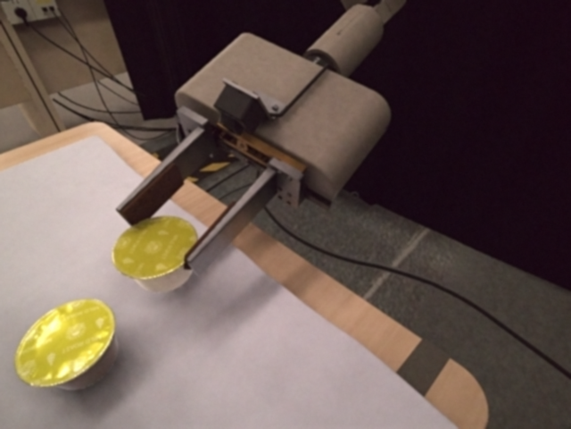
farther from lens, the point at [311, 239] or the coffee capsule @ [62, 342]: point at [311, 239]
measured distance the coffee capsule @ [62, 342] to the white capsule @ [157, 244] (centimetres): 7.4
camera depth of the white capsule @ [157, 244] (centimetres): 21.0
